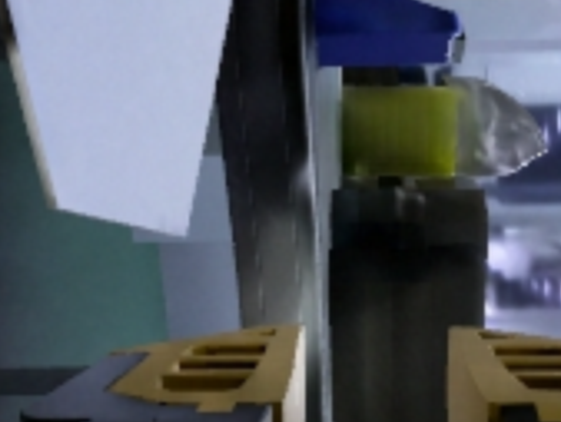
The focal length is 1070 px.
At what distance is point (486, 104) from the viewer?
1.384 metres

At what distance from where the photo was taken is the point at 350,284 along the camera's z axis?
3.041 feet

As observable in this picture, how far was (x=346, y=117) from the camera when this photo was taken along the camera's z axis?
1390 millimetres

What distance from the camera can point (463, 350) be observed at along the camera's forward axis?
0.145 meters

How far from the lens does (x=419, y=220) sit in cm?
99.3

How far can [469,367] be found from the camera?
0.132 metres

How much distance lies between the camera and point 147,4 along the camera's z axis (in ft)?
0.958

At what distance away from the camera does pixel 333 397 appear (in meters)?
0.997
